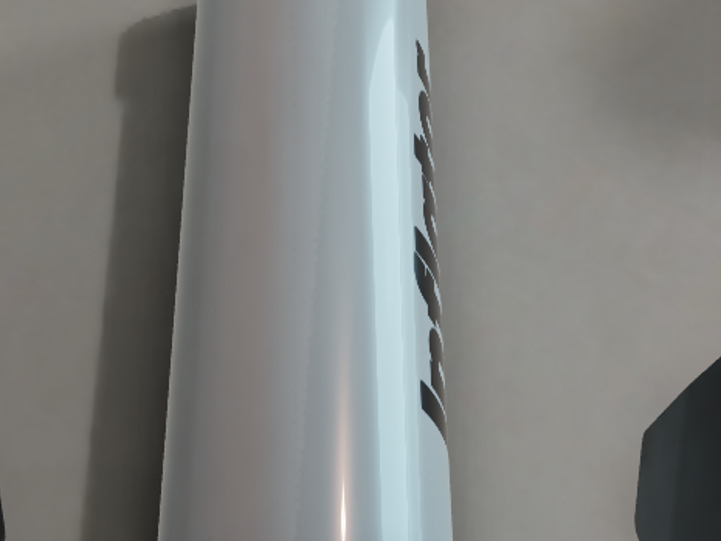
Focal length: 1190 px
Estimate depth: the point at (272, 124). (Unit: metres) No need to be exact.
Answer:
approx. 0.15 metres
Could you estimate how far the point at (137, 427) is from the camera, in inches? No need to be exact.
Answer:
approx. 7 inches
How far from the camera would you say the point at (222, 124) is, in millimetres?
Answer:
approx. 154 millimetres
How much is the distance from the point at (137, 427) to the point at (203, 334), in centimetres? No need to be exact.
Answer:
approx. 3 centimetres
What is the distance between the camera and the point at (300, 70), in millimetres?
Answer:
approx. 154 millimetres
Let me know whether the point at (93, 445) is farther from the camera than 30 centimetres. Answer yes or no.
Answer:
no
